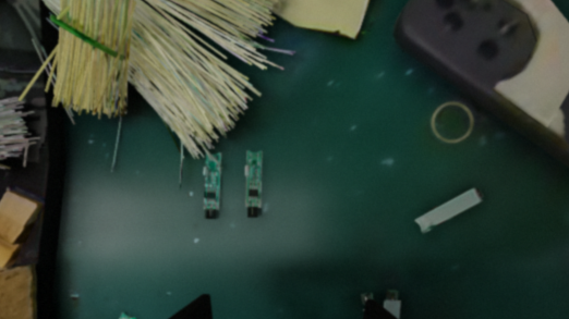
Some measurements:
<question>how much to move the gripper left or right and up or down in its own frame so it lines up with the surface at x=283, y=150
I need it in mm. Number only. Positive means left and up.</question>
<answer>(3, 53)</answer>
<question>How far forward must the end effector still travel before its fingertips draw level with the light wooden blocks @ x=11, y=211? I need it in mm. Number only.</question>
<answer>33</answer>
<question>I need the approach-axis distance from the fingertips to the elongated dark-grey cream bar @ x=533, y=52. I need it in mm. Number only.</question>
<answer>66</answer>
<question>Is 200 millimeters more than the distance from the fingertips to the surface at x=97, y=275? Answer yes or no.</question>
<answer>yes</answer>
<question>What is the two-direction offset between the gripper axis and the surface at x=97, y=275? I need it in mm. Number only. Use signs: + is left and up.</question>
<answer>(107, -13)</answer>
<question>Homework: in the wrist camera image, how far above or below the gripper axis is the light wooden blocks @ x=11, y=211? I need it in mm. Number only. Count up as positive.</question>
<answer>26</answer>
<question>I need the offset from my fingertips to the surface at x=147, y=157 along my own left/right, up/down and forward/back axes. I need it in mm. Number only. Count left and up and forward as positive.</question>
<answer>(79, 49, 59)</answer>
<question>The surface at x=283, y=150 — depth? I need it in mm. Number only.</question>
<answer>142</answer>
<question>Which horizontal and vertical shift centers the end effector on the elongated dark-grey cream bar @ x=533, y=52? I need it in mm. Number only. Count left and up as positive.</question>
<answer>(-119, 101)</answer>
